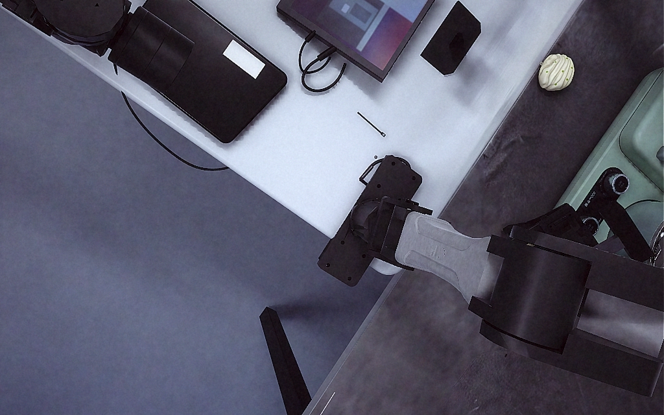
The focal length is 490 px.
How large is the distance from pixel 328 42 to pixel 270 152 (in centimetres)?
17.0

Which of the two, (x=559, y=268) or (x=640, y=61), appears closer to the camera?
(x=559, y=268)

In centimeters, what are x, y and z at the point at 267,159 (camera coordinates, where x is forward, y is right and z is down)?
(69.9, -9.2, -6.9)

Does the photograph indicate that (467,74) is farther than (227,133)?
Yes

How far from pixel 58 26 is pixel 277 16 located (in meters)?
0.368

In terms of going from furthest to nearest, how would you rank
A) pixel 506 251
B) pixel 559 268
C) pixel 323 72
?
pixel 323 72 > pixel 506 251 > pixel 559 268

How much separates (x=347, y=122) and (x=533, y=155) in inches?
12.88

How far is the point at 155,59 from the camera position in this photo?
43.5 cm

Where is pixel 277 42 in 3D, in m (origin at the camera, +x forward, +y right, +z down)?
(0.678, -0.075, -0.229)

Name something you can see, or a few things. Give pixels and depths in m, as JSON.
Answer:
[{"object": "cream swirled bun", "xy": [548, 76], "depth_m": 0.773}]

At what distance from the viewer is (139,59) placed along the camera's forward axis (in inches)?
17.04

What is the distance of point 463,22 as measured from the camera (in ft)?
2.433

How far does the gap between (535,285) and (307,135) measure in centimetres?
43.1

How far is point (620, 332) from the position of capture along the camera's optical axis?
376 millimetres

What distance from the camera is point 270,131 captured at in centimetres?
69.4

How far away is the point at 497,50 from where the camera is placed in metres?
0.770

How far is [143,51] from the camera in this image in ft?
1.411

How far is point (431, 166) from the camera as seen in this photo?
76.9 cm
